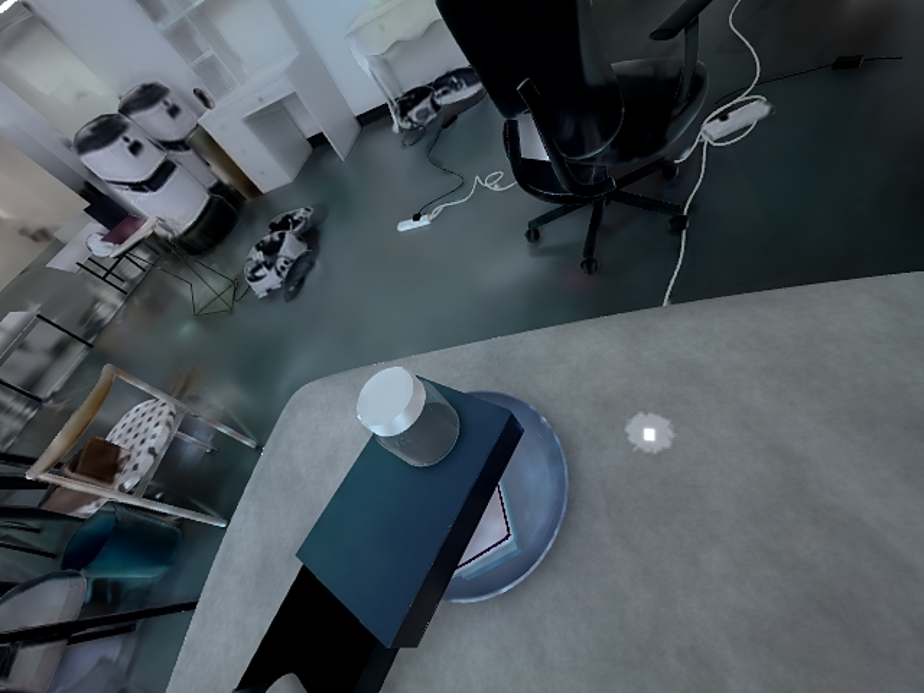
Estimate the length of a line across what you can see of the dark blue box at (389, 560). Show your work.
True size ≈ 16.2 cm
Opposite edges: (314, 523), (445, 588)
Size in pixels = √((445 - 314)² + (588 - 523)²) = 146 px
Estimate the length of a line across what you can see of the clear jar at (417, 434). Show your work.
True size ≈ 7.3 cm
Opposite edges: (398, 456), (447, 402)
Size in pixels = √((447 - 398)² + (456 - 402)²) = 73 px
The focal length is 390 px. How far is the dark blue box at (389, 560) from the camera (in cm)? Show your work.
Distance from the camera = focal length × true size / size in pixels = 390 × 16.2 / 146 = 43.3 cm
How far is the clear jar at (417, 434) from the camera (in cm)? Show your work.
Distance from the camera = focal length × true size / size in pixels = 390 × 7.3 / 73 = 39.0 cm
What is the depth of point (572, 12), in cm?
93.8
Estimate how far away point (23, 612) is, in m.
1.081
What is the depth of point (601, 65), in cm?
98.9
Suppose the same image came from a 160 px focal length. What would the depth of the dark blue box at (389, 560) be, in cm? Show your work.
Distance from the camera = focal length × true size / size in pixels = 160 × 16.2 / 146 = 17.8 cm
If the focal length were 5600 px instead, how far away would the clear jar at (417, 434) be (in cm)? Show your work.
Distance from the camera = focal length × true size / size in pixels = 5600 × 7.3 / 73 = 560.0 cm
